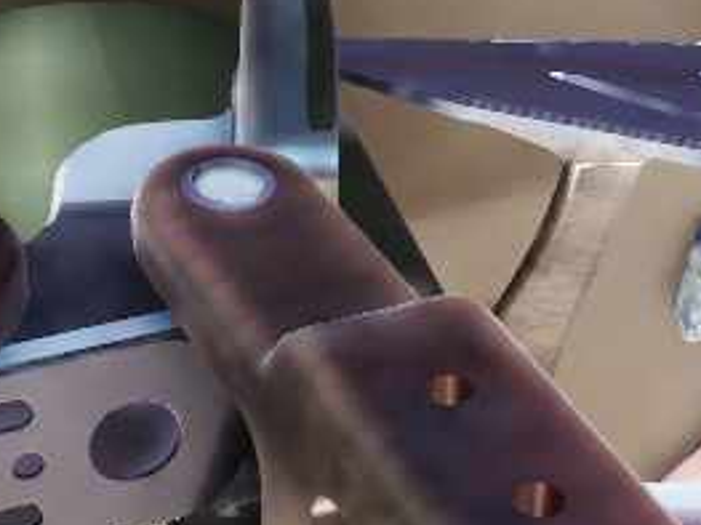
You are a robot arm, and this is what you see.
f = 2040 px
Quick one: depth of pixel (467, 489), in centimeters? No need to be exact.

About 9 cm

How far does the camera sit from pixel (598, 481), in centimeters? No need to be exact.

About 9 cm

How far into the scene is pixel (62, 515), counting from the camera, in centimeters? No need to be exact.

About 12 cm

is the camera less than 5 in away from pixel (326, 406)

Yes

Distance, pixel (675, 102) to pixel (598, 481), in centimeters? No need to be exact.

About 4 cm

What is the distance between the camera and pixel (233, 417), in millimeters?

About 125 mm

